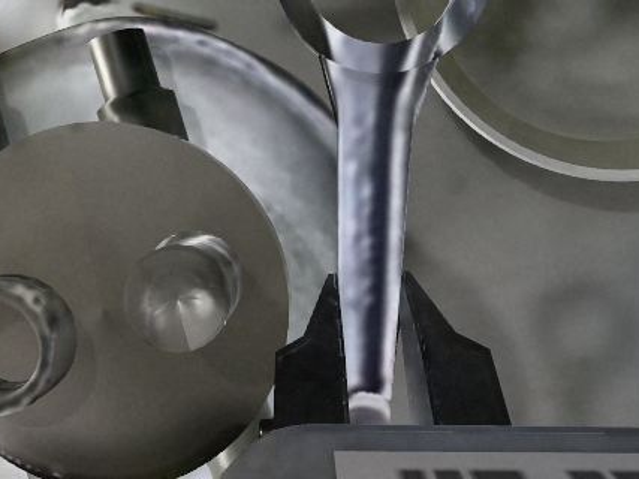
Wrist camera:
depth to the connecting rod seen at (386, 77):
0.168 meters
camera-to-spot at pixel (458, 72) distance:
0.438 meters
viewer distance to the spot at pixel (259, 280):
0.220 meters
